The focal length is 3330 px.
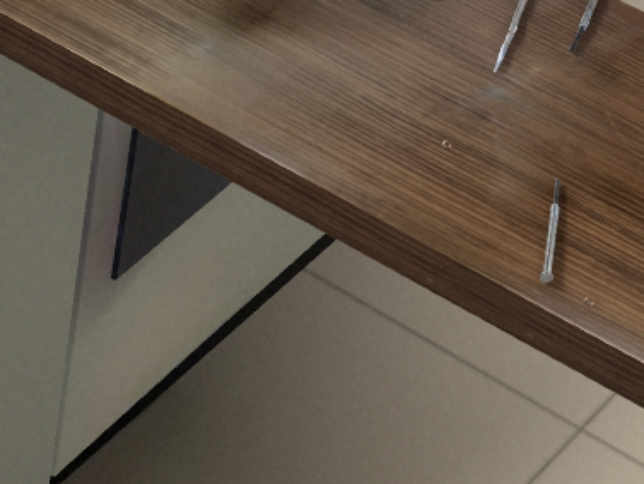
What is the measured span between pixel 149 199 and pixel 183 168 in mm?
52

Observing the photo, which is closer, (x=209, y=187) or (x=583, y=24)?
(x=583, y=24)

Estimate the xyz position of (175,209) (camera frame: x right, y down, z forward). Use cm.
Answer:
(-13.4, -3.0, 304.6)

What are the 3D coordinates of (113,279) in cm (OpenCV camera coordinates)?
(-18.8, 3.4, 301.1)

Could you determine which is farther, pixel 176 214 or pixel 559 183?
pixel 176 214

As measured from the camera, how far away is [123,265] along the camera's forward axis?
3.010m

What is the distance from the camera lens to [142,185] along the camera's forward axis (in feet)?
9.703

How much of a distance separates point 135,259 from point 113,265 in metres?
0.031

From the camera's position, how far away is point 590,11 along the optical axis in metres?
2.339

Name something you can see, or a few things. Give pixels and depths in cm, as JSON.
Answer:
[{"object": "precision screwdriver", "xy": [549, 259], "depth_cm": 213.7}]

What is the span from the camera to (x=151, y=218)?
300.9 centimetres

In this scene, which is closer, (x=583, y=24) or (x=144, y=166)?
(x=583, y=24)

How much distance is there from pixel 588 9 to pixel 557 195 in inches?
8.02

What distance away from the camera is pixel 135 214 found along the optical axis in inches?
117.17

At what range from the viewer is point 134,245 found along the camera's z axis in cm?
300.7

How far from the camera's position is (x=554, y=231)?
2.159m

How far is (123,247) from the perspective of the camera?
298.9cm

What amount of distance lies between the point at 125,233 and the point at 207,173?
129 millimetres
